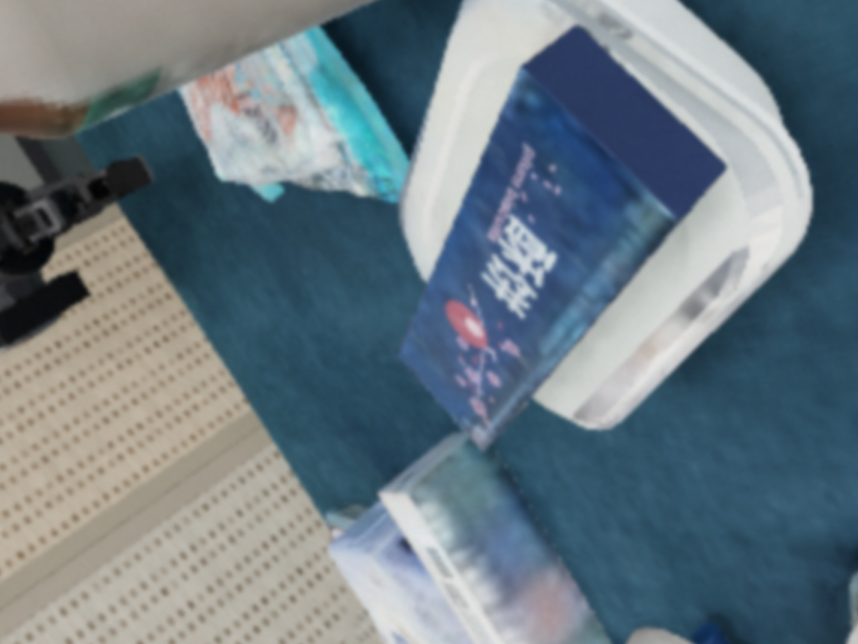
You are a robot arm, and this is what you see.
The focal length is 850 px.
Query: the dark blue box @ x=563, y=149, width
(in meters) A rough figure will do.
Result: 0.06 meters
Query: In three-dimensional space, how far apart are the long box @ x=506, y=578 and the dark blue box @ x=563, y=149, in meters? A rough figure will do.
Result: 0.41 meters
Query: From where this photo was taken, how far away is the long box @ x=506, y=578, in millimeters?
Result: 588 millimeters
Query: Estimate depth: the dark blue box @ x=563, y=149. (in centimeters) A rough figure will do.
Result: 23 centimeters
